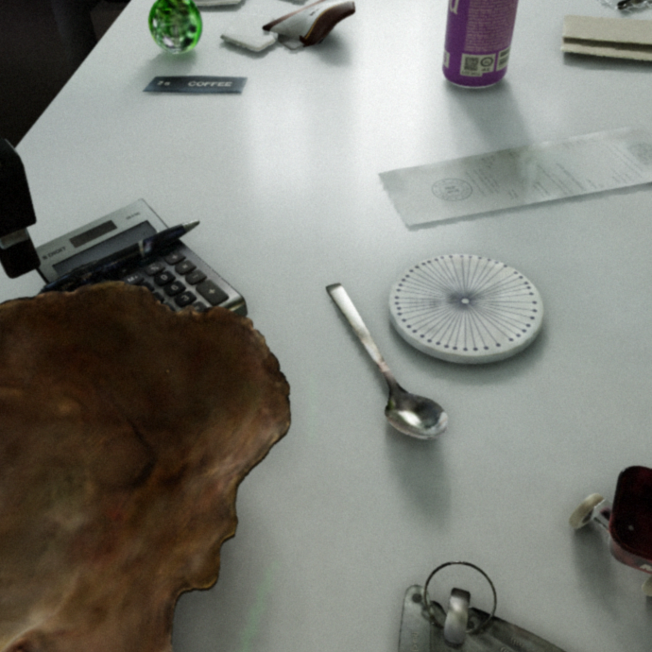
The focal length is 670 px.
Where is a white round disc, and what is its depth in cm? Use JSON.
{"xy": [462, 295], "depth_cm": 46.6}
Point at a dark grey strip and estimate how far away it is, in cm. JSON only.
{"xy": [175, 82], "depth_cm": 74.4}
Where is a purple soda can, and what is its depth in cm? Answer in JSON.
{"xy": [475, 56], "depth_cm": 66.0}
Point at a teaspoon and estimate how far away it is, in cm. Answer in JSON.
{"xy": [431, 418], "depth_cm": 39.6}
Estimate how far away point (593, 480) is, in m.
0.37
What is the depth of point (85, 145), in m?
0.67
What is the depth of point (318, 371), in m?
0.44
